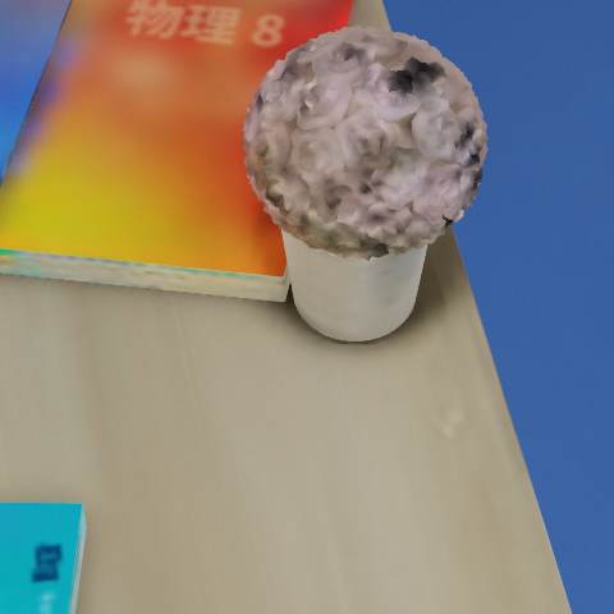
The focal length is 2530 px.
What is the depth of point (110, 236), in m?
1.342
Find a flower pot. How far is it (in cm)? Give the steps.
Location: (363, 177)
Edges: (270, 216), (487, 134)
Size in the image = √((487 - 270)² + (216 - 134)²) = 232 px
Physical size ≈ 11.4 cm
Distance from the camera = focal length × physical size / size in the image = 2530 × 11.4 / 232 = 124.3 cm
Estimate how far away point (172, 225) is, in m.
1.347
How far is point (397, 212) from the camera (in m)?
1.217
